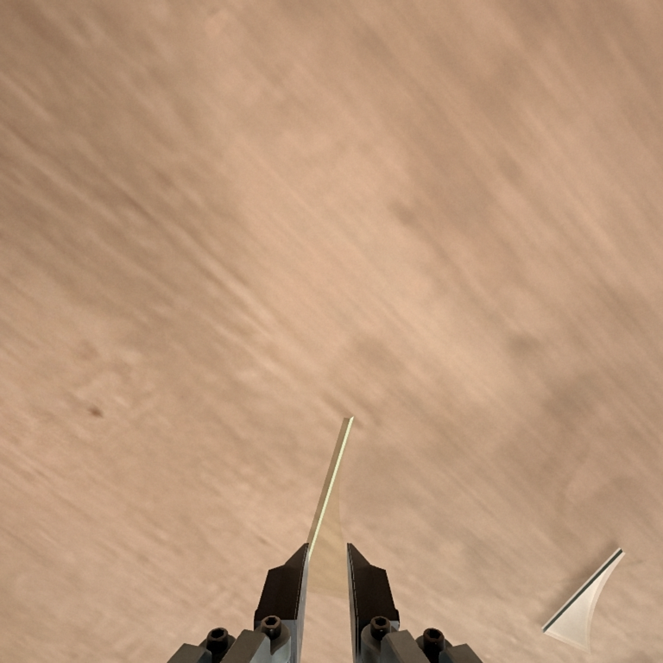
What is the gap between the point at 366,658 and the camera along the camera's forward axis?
0.322ft

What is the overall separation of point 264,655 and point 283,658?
0.034 ft

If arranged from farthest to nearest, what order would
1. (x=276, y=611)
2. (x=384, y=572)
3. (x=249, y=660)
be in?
(x=384, y=572), (x=276, y=611), (x=249, y=660)

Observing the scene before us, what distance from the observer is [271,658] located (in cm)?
9.4

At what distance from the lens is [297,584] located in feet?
0.41

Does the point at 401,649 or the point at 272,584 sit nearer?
the point at 401,649

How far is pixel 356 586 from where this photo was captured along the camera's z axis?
0.12m

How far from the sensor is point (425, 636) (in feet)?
0.32

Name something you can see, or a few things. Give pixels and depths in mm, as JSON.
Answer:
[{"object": "small clear glass triangle", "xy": [577, 632], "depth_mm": 242}]

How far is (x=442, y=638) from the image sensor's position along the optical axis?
0.10 meters

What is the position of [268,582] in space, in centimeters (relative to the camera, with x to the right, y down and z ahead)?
(-2.0, 8.1, 12.7)

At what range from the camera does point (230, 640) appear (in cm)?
9.9

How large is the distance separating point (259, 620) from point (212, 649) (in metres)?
0.02

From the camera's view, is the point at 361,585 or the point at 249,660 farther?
the point at 361,585

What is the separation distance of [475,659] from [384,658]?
2.1 centimetres

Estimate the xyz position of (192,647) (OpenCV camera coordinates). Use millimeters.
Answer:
(-31, 70, 87)

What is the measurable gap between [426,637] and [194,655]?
0.05 metres

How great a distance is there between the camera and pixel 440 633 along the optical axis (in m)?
0.10
